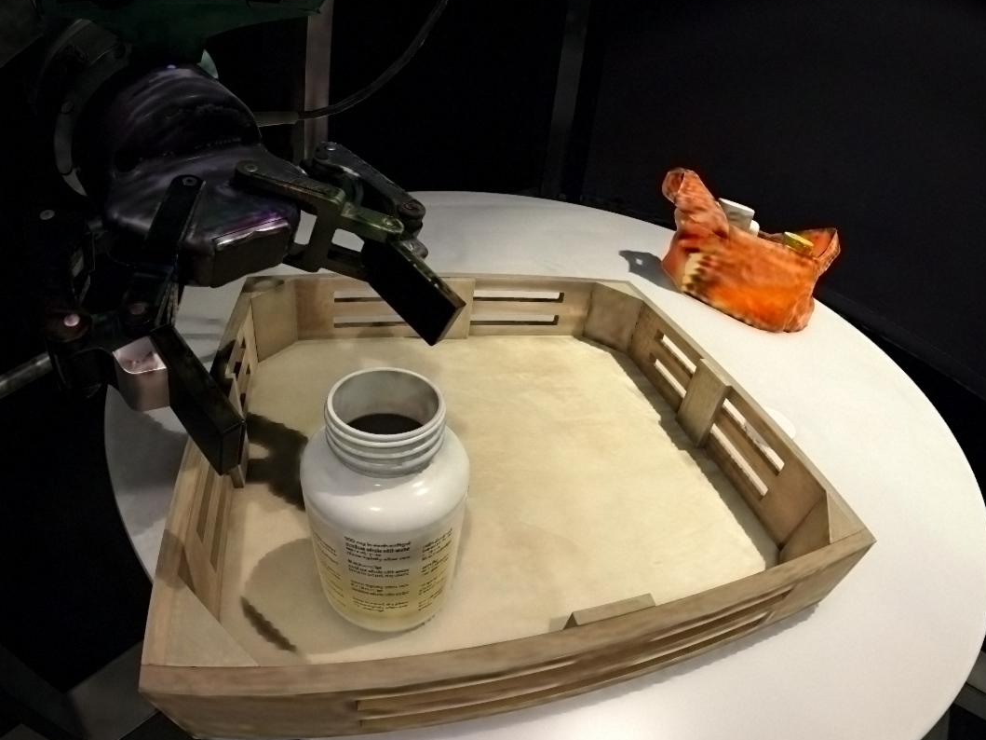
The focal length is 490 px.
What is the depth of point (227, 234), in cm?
13.8
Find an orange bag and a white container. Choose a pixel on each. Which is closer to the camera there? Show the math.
Orange bag: at (719, 276), depth ≈ 50.0 cm
White container: at (373, 557), depth ≈ 14.4 cm
Compare the depths: 14.4 < 50.0
Closer to the camera: white container
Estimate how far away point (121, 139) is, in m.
0.12
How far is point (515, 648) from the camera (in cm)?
13.2
